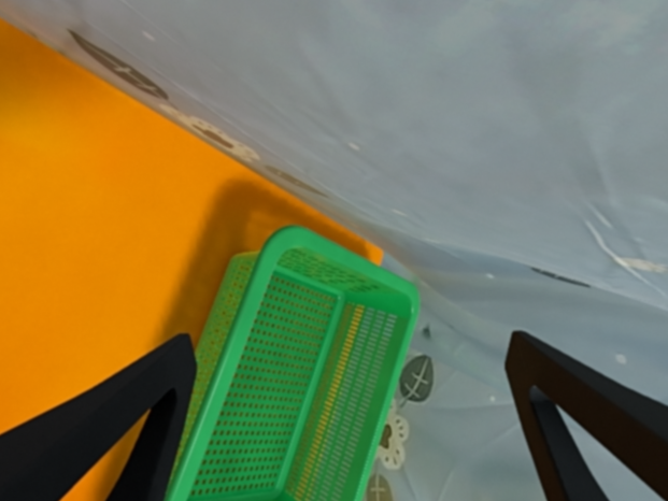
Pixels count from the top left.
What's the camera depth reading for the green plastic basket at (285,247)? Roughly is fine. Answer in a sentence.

The distance between the lens and the green plastic basket at (285,247) is 14 inches.

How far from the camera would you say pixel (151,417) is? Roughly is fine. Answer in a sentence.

Relative to the camera, pixel (151,417) sits at a depth of 4 inches.

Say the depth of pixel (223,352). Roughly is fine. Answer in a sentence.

Pixel (223,352) has a depth from the camera of 13 inches.

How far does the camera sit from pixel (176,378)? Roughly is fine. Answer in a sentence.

In camera coordinates, pixel (176,378) has a depth of 4 inches.

